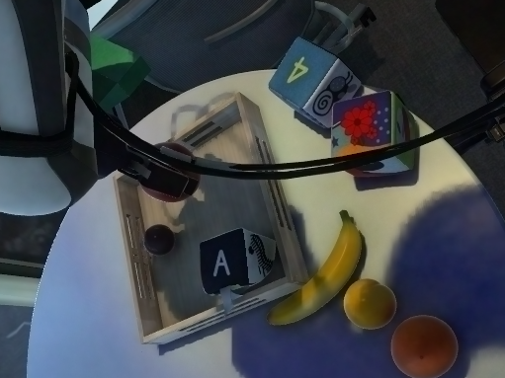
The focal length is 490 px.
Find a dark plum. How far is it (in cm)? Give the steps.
Location: (160, 234)
Endpoints: (143, 239), (174, 239)
Size in pixels = 174 − 143 = 31 px
Real size ≈ 4.9 cm
Distance from the camera = focal length × real size / size in pixels = 490 × 4.9 / 31 = 77.5 cm
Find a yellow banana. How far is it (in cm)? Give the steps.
Location: (341, 263)
Endpoints: (289, 323), (356, 228)
Size in pixels = √((356 − 289)² + (323 − 228)²) = 116 px
Real size ≈ 15.3 cm
Distance from the camera = focal length × real size / size in pixels = 490 × 15.3 / 116 = 64.6 cm
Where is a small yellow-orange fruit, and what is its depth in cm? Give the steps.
Location: (369, 293)
Endpoints: (345, 292), (393, 316)
Size in pixels = √((393 − 345)² + (316 − 292)²) = 54 px
Real size ≈ 6.1 cm
Distance from the camera = focal length × real size / size in pixels = 490 × 6.1 / 54 = 55.4 cm
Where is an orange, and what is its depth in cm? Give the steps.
Location: (419, 335)
Endpoints: (391, 347), (457, 347)
Size in pixels = 457 − 391 = 66 px
Real size ≈ 6.7 cm
Distance from the camera = focal length × real size / size in pixels = 490 × 6.7 / 66 = 49.7 cm
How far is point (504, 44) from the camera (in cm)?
64.1
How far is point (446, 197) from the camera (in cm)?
58.4
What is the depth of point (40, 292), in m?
1.001
